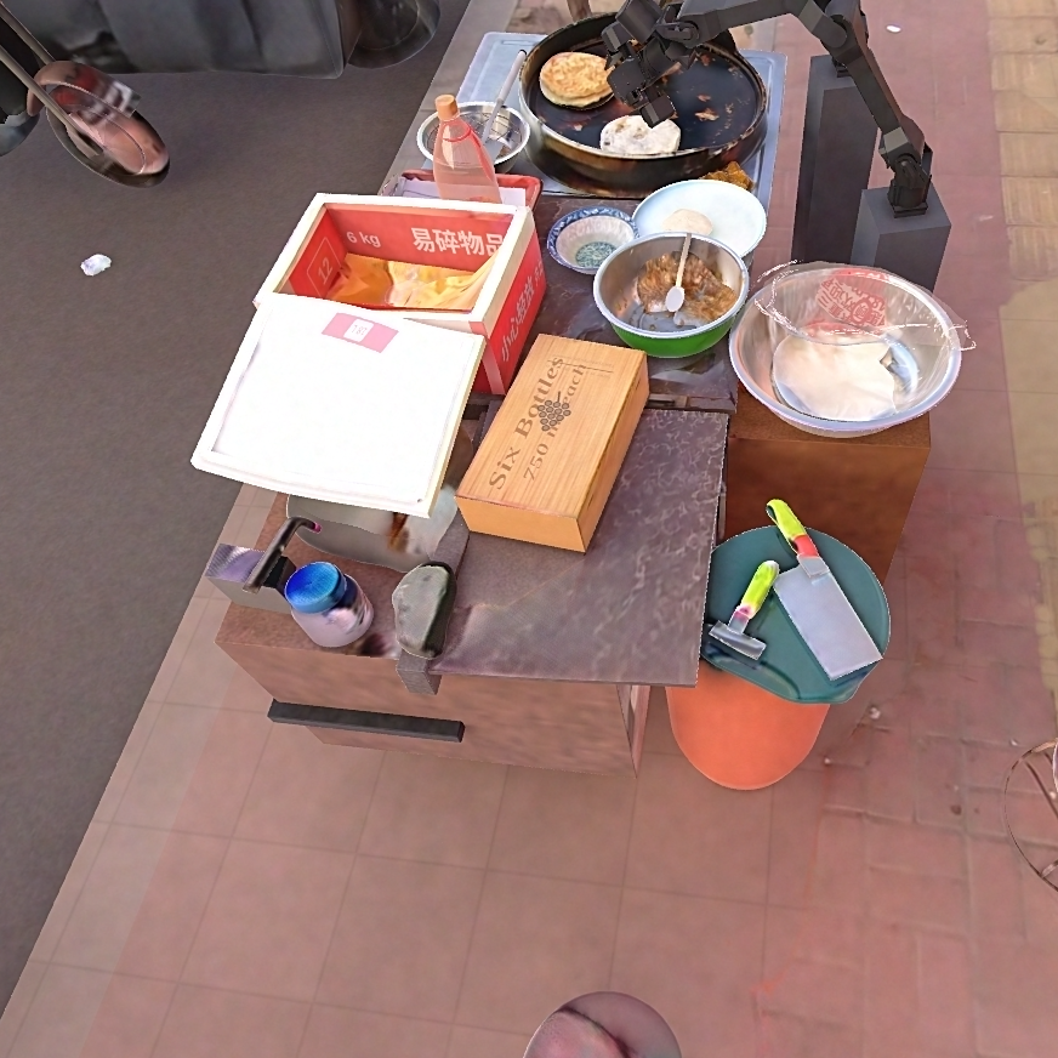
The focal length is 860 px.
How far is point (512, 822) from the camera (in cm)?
182.8
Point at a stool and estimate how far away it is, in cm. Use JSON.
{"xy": [607, 1042], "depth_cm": 138.2}
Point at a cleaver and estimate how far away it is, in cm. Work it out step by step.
Pixel: (802, 602)
Endpoints: (783, 605), (833, 575)
Apparent span = √((833 − 783)² + (605 − 575)²) = 58 px
Real span ≈ 9.1 cm
Distance = focal length × real span / apparent span = 860 × 9.1 / 58 = 134.9 cm
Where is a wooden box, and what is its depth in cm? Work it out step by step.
Pixel: (535, 462)
Endpoints: (496, 415), (621, 466)
Apparent span = √((621 − 496)² + (466 − 415)²) = 135 px
Real span ≈ 21.2 cm
Distance = focal length × real span / apparent span = 860 × 21.2 / 135 = 135.1 cm
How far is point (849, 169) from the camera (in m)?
2.102
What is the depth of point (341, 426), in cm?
135.8
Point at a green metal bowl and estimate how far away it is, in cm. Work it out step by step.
Pixel: (661, 337)
Endpoints: (616, 332), (731, 249)
Apparent span = √((731 − 616)² + (332 − 249)²) = 142 px
Real span ≈ 25.9 cm
Distance = focal length × real span / apparent span = 860 × 25.9 / 142 = 156.9 cm
